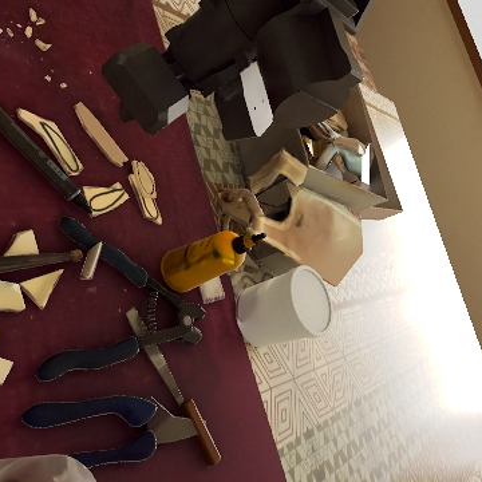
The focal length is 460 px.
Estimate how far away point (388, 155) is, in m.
1.210
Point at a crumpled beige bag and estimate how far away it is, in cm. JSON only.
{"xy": [289, 233], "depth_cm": 59.8}
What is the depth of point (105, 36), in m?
0.548
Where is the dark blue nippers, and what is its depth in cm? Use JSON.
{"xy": [181, 328], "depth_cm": 46.9}
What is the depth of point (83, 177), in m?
0.459
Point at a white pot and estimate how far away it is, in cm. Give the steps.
Position in the image: (260, 316)
Edges: (237, 319), (330, 296)
Apparent span = √((330 − 237)² + (319 − 296)²) = 96 px
Physical span ≈ 11.8 cm
Depth = focal length × physical span ÷ apparent span = 460 × 11.8 ÷ 96 = 56.5 cm
